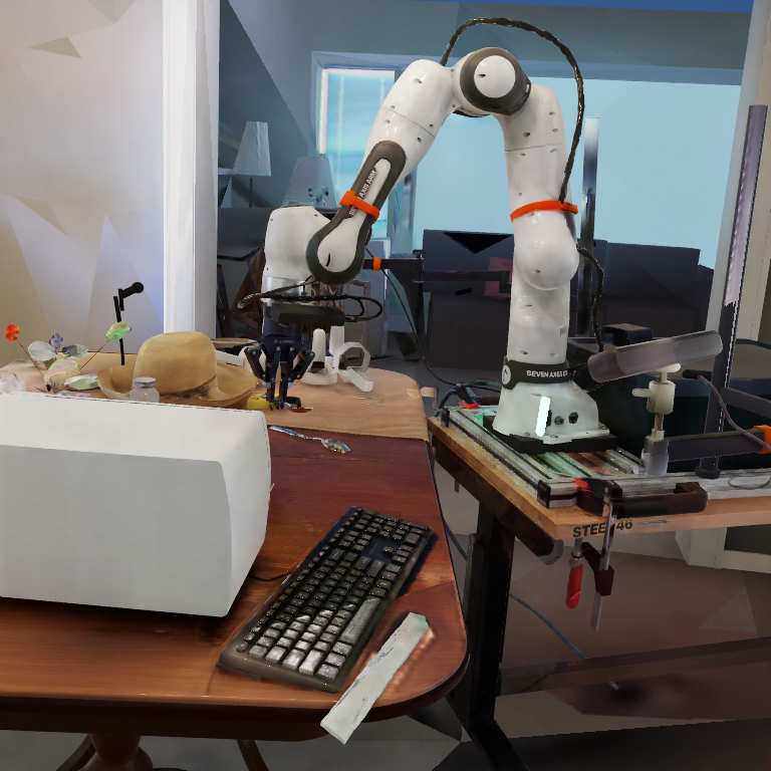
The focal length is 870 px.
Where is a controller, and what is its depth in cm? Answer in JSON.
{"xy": [363, 379], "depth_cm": 209.6}
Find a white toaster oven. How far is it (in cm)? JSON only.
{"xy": [158, 479], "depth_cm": 95.6}
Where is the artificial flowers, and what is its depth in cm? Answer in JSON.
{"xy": [67, 378], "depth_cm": 196.0}
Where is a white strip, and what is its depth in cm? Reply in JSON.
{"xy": [411, 627], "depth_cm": 101.9}
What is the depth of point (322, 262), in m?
1.454
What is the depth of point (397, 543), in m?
1.235
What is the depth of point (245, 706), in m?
0.873
